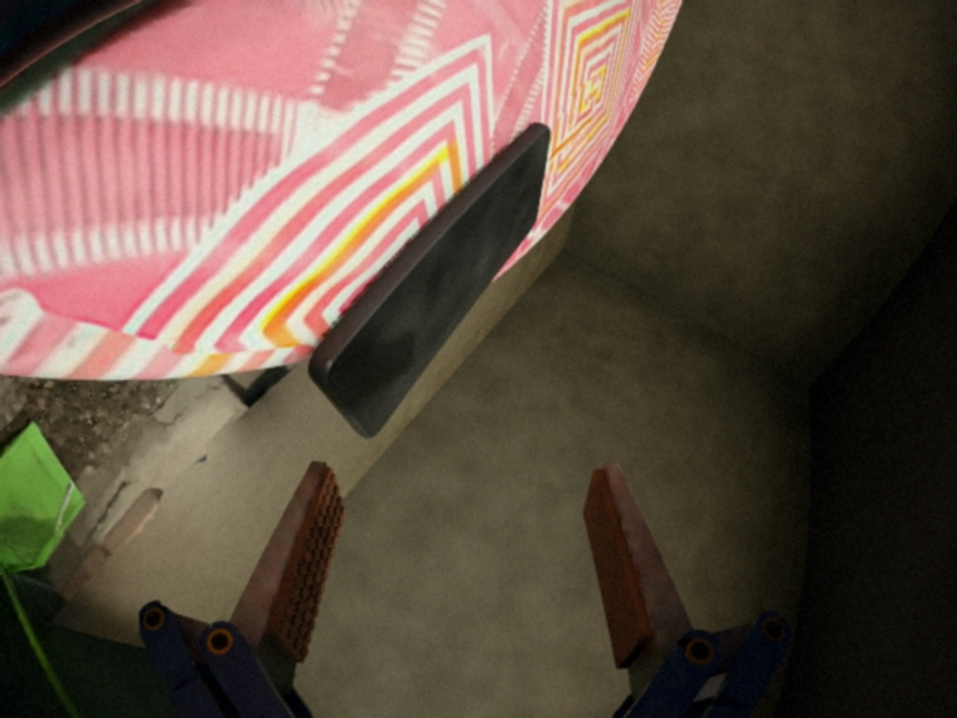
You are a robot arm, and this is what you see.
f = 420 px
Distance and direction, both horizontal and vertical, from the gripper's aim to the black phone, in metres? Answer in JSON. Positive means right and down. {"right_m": -0.015, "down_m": -0.037}
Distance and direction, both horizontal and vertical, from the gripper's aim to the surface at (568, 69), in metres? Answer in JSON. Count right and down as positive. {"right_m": 0.053, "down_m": -0.139}
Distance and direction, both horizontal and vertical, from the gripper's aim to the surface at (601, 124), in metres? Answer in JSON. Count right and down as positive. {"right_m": 0.107, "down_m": -0.117}
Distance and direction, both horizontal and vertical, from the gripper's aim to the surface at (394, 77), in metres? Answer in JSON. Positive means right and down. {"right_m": -0.018, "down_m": -0.112}
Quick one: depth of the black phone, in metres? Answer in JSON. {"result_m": 0.160}
